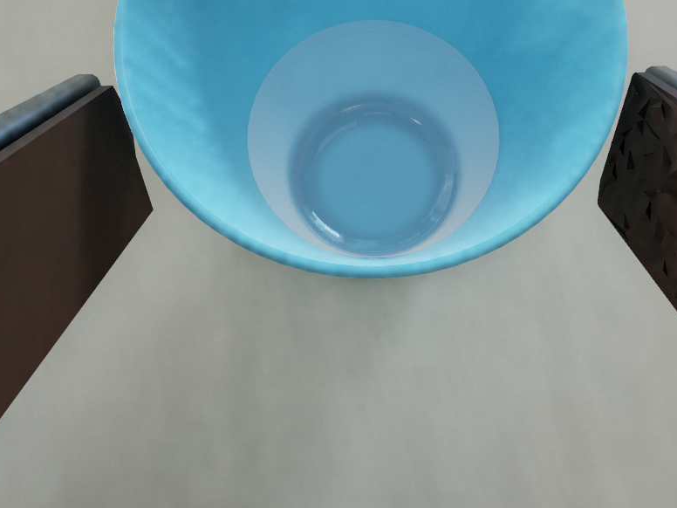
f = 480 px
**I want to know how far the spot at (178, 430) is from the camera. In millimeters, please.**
About 145 mm.

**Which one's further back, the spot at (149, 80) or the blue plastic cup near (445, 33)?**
The blue plastic cup near (445, 33).

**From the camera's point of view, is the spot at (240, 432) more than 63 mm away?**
Yes.

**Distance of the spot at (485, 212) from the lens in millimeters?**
About 93 mm.

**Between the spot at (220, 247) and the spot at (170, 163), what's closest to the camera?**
The spot at (170, 163).

